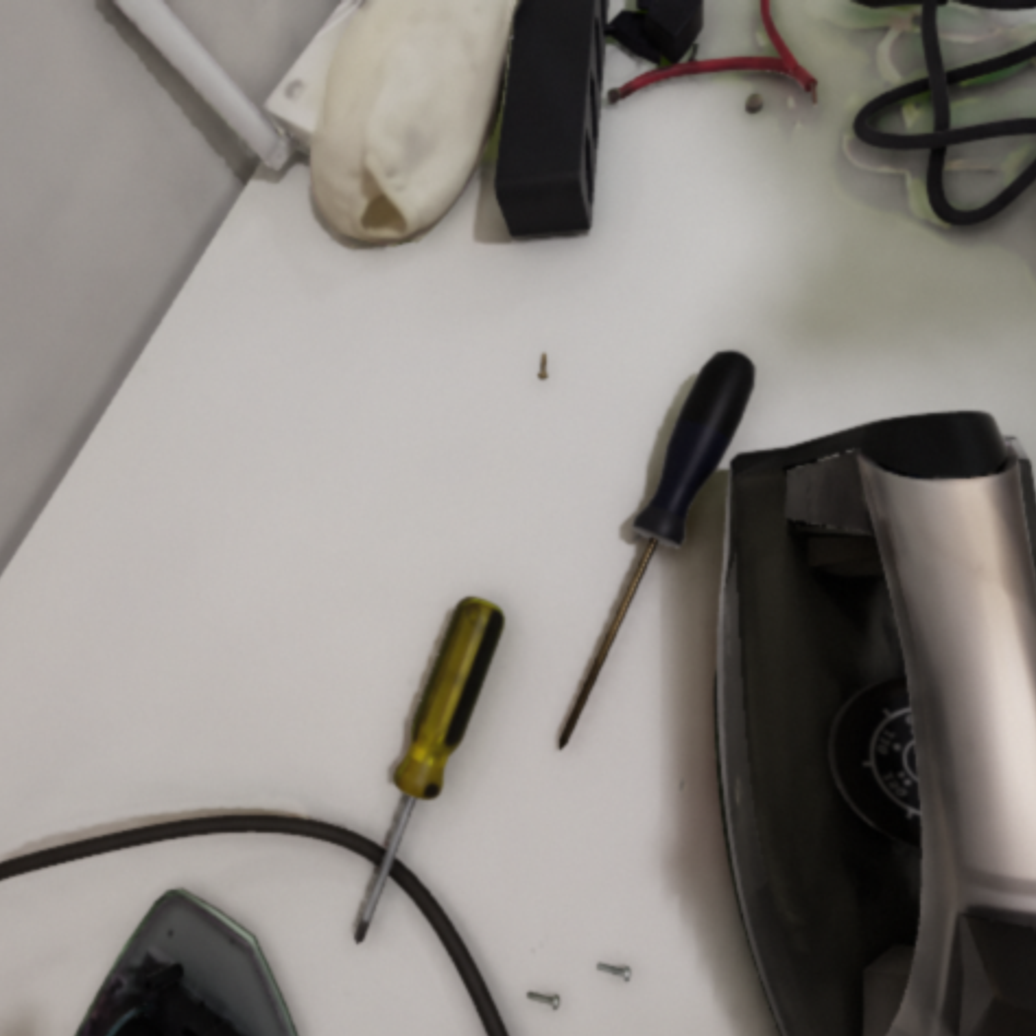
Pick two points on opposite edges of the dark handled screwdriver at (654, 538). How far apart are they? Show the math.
Physical size ~ 18.8 cm
Edge pixels: (559, 748), (739, 352)
Size in the image = sqrt((739 - 559)**2 + (748 - 352)**2) = 435 px
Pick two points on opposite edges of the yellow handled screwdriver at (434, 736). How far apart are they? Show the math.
Physical size ~ 15.4 cm
Edge pixels: (356, 944), (486, 599)
Size in the image = sqrt((486 - 356)**2 + (944 - 599)**2) = 369 px
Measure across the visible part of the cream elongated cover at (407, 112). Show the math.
Physical size ~ 10.5 cm
Edge pixels: (325, 94), (493, 132)
Size in the image = sqrt((493 - 325)**2 + (132 - 94)**2) = 172 px
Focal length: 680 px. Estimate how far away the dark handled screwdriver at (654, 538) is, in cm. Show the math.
Depth = focal length * physical size / size in the image = 680 * 18.8 / 435 = 29.4 cm
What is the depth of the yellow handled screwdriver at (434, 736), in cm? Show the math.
Depth = focal length * physical size / size in the image = 680 * 15.4 / 369 = 28.4 cm
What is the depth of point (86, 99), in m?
0.36
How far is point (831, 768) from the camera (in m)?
0.22
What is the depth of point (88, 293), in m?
0.40
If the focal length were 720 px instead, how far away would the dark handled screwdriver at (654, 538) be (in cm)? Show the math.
Depth = focal length * physical size / size in the image = 720 * 18.8 / 435 = 31.1 cm
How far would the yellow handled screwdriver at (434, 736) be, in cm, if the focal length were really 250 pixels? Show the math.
Depth = focal length * physical size / size in the image = 250 * 15.4 / 369 = 10.4 cm
